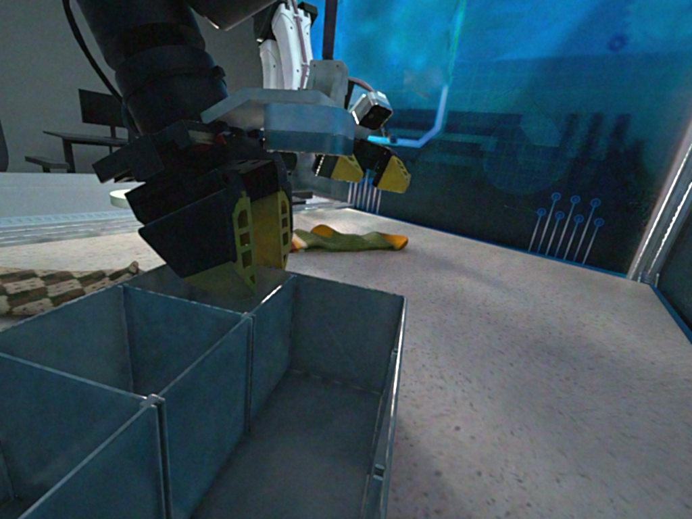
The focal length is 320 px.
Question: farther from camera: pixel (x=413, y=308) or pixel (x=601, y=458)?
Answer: My answer is pixel (x=413, y=308).

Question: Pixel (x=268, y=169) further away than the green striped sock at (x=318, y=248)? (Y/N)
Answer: N

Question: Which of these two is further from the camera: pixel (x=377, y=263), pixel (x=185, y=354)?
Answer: Pixel (x=377, y=263).

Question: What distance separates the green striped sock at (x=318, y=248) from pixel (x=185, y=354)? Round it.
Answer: Somewhere around 35 cm.

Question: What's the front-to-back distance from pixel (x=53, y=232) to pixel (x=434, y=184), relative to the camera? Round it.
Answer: Approximately 42 cm.

